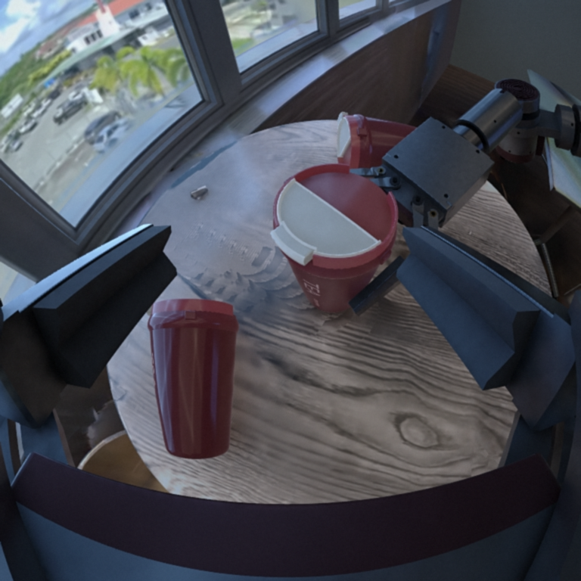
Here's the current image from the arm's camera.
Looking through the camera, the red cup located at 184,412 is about eight inches away.
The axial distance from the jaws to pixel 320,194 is four inches.
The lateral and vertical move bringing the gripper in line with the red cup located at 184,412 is three inches left and six inches down.
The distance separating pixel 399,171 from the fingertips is seven inches.
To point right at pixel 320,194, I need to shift one inch right and zero inches up.
